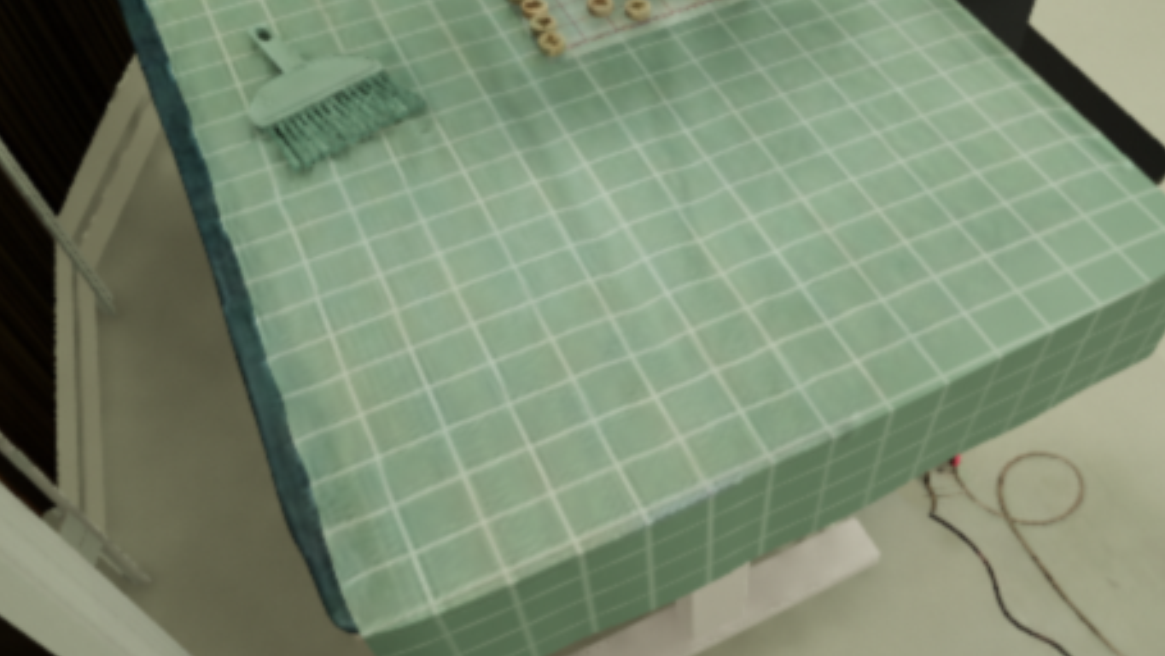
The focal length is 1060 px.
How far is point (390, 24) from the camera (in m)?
1.007
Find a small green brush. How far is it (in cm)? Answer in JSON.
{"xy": [293, 96], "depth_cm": 93.8}
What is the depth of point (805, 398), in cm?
76.3
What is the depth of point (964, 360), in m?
0.783
